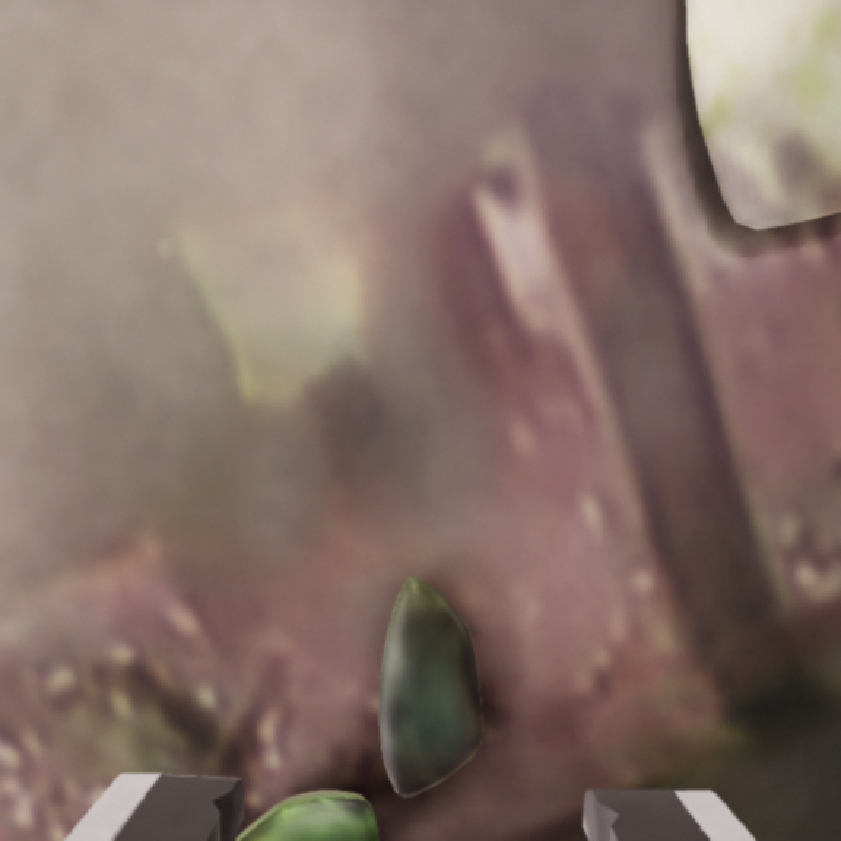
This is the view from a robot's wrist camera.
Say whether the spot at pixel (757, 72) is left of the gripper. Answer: Nope.
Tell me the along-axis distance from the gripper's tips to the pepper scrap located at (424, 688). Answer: About 6.1 centimeters.
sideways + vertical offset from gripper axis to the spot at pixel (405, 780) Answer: 0.1 centimeters to the left, then 2.6 centimeters down.
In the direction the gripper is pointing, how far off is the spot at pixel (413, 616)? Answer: About 6.0 centimeters.
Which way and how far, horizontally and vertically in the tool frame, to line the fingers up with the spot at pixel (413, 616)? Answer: 0.1 centimeters to the right, then 1.1 centimeters up.
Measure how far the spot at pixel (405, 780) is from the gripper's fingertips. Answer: About 6.8 centimeters.
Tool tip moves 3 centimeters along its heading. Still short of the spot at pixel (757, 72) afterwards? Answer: Yep.
